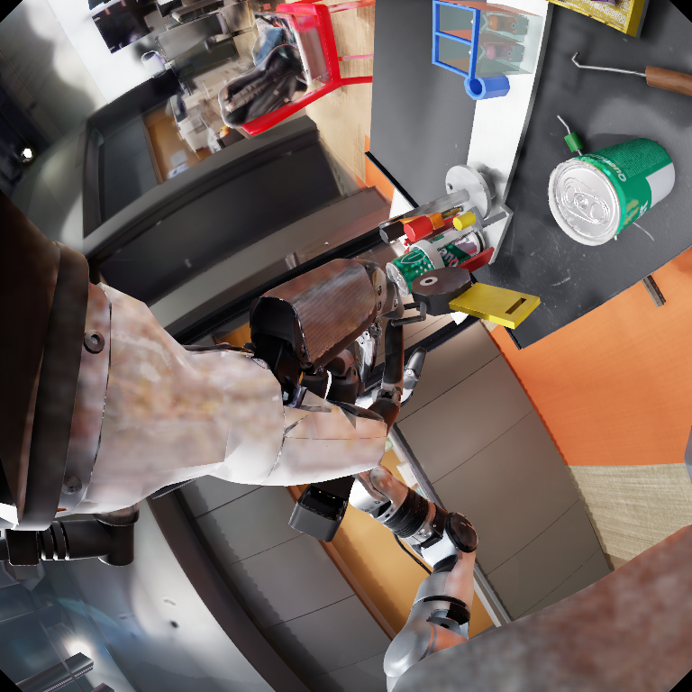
(1) Compared with pixel (130, 338), is pixel (360, 279) farther from the camera? Return a boolean.
Solution: True
(2) How far is the green can near (627, 177) away from pixel (130, 338) (cm)?
Solution: 22.8
(3) Judging by depth only, is pixel (142, 315) nearer to the viewer than the green can near (627, 177)? Return a boolean.
Solution: True
(4) Pixel (312, 292) vs pixel (100, 521): is the first one farther from the camera? Return a boolean.
Solution: True
(5) Pixel (81, 497) nearer to the lens than pixel (317, 454)? Return a boolean.
Solution: True
